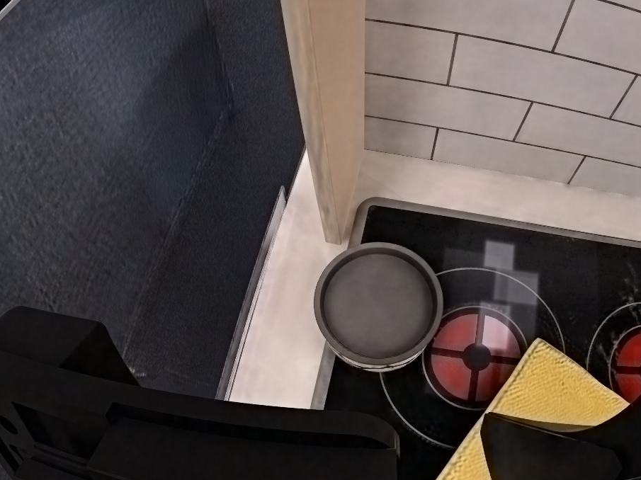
Would the tool's pointing direction hit within 4 cm of the point at <355, 141>?
no
Would the tool's pointing direction hit within 3 cm of the round container at <353, 311>?
yes
Would the tool's pointing direction hit within 4.4 cm of the point at <395, 104>?
no
Is the round container at <353, 311> beyond where the jaws end up after a 5 cm advance along their pointing direction?
yes
If the gripper moves 22 cm in the direction it points, is it still short of the point at <47, 276>, or not?
no
In order to align with the point at <47, 276>, should the arm translate left or right?
left
What's the approach distance from the fingertips to the point at <395, 104>?
around 15.5 cm
The point at <355, 141>: how far in front of the fingers, along the direction the hand points?
around 14.3 cm
